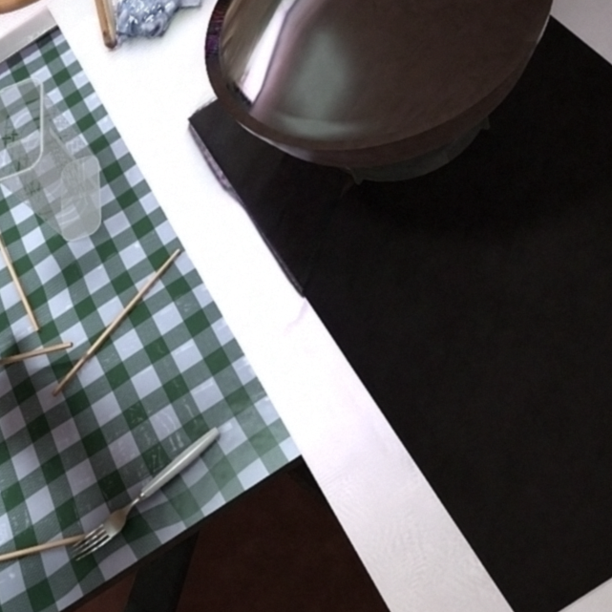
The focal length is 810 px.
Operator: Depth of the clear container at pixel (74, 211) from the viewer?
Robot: 1.063 metres.
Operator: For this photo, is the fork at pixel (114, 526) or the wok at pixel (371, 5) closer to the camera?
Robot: The wok.
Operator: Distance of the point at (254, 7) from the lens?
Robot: 0.842 metres.
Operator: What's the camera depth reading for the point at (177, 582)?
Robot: 1.496 metres.
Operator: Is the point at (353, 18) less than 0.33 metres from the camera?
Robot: No.
